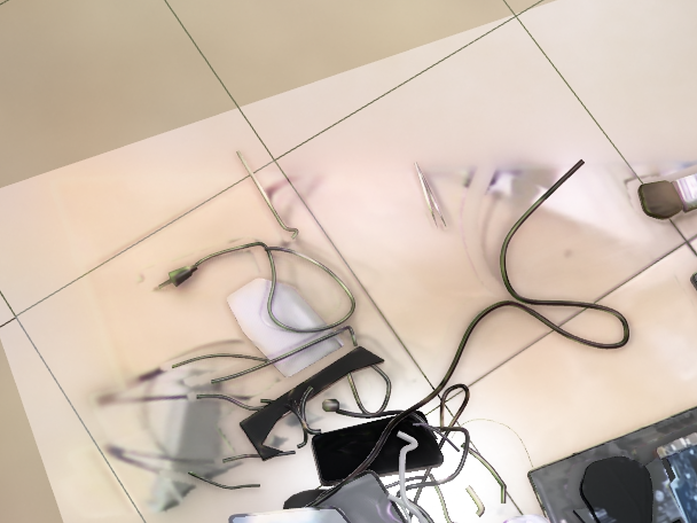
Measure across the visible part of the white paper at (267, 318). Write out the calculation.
Physical span ≈ 11.1 cm
Edge pixels: (234, 292), (302, 346)
Apparent span = √((302 − 234)² + (346 − 292)²) = 87 px
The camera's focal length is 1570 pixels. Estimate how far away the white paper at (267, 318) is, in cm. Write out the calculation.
Depth = focal length × physical span / apparent span = 1570 × 11.1 / 87 = 200.3 cm
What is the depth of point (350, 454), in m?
1.93
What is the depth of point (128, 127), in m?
2.08
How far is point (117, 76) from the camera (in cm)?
210.1
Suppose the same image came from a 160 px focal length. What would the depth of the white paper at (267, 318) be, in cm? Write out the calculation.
Depth = focal length × physical span / apparent span = 160 × 11.1 / 87 = 20.4 cm
